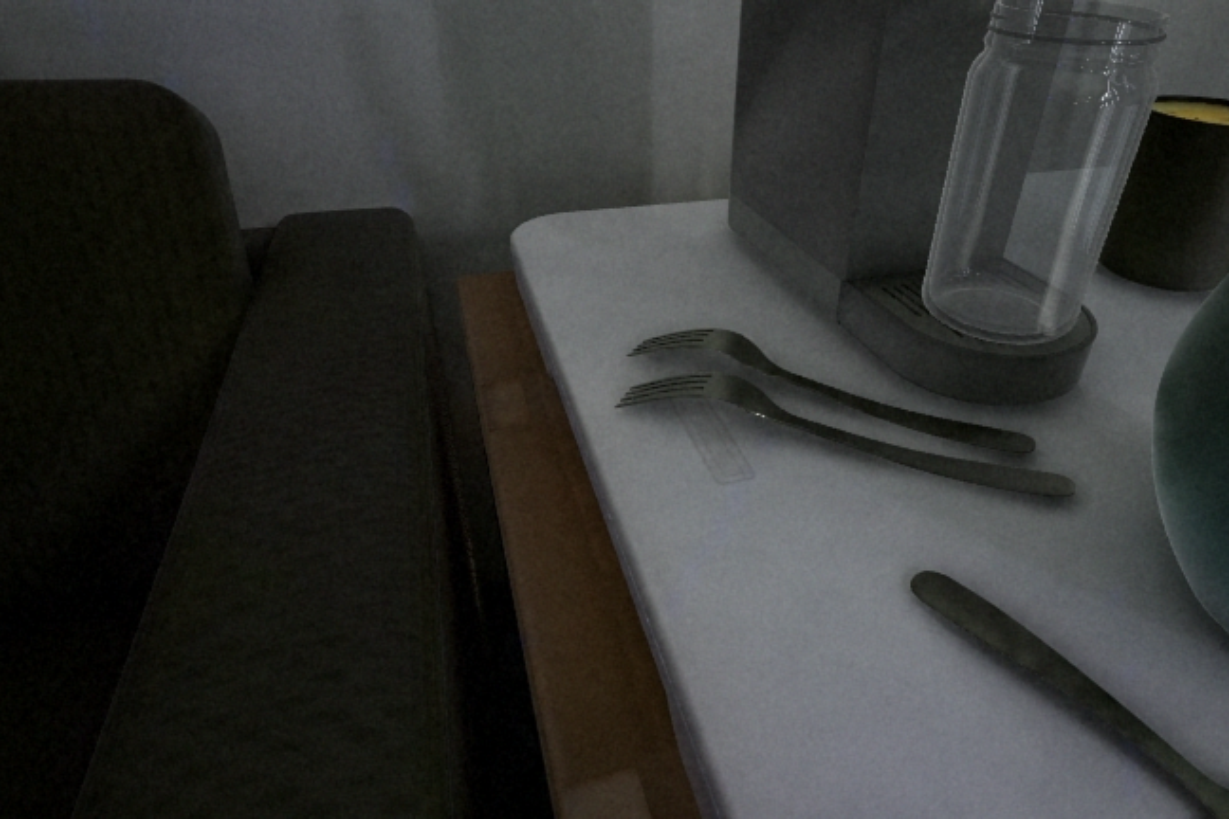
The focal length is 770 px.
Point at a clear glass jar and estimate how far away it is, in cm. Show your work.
Pixel: (1044, 105)
Endpoints: (952, 149), (1124, 186)
Size in the image = √((1124 − 952)² + (186 − 149)²) = 176 px
True size ≈ 7.2 cm
Depth = focal length × true size ÷ size in the image = 770 × 7.2 ÷ 176 = 31.5 cm
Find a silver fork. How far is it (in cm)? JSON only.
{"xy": [733, 340], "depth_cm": 37.5}
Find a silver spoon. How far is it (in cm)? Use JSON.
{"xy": [1042, 658], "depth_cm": 23.4}
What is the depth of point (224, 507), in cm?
36.0
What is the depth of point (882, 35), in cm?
34.7
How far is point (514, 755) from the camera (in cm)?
93.9
